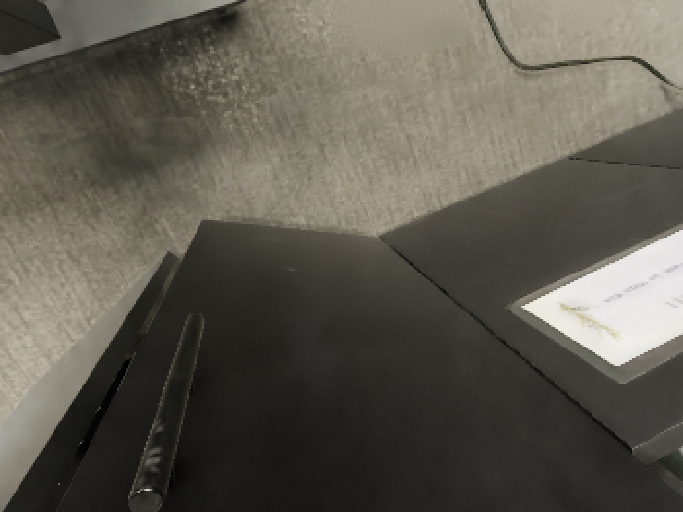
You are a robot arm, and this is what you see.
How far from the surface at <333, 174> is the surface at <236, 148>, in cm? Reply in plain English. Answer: Measured point to point, the surface at <236, 148> and the surface at <333, 174> are 18.9 centimeters apart.
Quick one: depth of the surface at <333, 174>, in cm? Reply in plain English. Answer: From where the picture was taken, the surface at <333, 174> is about 87.8 centimeters away.
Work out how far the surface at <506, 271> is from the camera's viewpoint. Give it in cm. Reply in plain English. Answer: Relative to the camera, the surface at <506, 271> sits at a depth of 53.4 centimeters.
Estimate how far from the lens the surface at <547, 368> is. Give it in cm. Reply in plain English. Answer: The surface at <547, 368> sits 36.3 centimeters from the camera.
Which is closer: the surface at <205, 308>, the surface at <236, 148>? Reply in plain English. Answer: Comparing the surface at <205, 308> and the surface at <236, 148>, the smaller distance from the camera belongs to the surface at <205, 308>.
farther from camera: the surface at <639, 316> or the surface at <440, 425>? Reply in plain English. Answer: Between the surface at <440, 425> and the surface at <639, 316>, the one that lies farther from the camera is the surface at <639, 316>.
